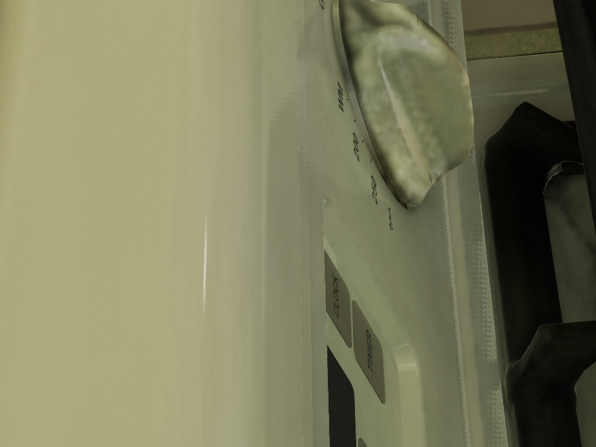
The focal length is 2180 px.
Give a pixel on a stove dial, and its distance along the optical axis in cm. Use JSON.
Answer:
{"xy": [416, 100], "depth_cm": 51.8}

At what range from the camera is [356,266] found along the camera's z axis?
46.5 centimetres

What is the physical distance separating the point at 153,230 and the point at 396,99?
0.137 meters

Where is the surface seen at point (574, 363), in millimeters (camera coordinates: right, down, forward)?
(89, 45, 700)

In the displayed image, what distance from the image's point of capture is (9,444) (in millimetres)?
349

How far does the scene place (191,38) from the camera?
427 millimetres

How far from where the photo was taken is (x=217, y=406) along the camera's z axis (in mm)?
355

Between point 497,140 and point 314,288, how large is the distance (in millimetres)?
386

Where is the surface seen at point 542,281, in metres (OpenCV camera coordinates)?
(0.084, 0.020, 0.747)

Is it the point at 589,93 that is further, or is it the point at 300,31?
the point at 589,93

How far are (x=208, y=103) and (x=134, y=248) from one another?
4.2 centimetres

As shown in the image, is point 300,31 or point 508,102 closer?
point 300,31

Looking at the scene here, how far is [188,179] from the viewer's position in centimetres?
39.5

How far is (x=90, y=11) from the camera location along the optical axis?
43.6 centimetres

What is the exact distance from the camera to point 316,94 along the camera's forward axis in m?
0.471

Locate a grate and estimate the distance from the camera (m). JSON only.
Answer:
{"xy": [516, 212], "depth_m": 0.771}

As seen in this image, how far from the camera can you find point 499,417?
53.5 cm

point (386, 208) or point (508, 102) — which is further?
point (508, 102)
